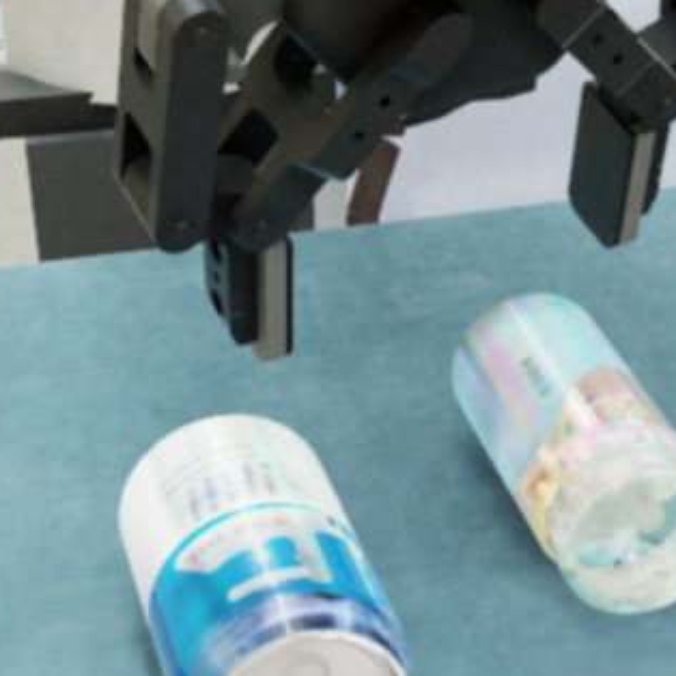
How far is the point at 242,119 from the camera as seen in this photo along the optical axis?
41.6cm

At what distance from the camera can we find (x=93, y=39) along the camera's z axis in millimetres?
948

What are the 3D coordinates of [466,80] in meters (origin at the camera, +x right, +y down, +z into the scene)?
(0.027, -0.054, 0.411)

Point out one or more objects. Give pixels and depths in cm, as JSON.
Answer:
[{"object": "clear plastic jar", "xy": [517, 369], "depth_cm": 62.9}]

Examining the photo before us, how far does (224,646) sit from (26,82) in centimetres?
53.1

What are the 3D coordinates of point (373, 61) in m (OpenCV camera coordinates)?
(0.007, -0.055, 0.392)

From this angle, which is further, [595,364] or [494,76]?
[595,364]

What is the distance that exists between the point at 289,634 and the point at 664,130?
156 mm

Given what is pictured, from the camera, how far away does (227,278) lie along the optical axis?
1.398ft

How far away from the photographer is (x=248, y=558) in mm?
512

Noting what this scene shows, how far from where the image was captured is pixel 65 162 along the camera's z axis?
3.141 ft

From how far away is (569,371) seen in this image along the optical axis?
61.6 cm

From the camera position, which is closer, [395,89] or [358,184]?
[395,89]

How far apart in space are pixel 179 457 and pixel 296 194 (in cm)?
17.1

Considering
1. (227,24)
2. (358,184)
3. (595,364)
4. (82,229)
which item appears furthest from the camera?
(358,184)

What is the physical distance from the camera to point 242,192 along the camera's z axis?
1.346 feet

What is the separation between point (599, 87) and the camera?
1.501 ft

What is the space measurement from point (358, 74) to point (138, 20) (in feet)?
0.149
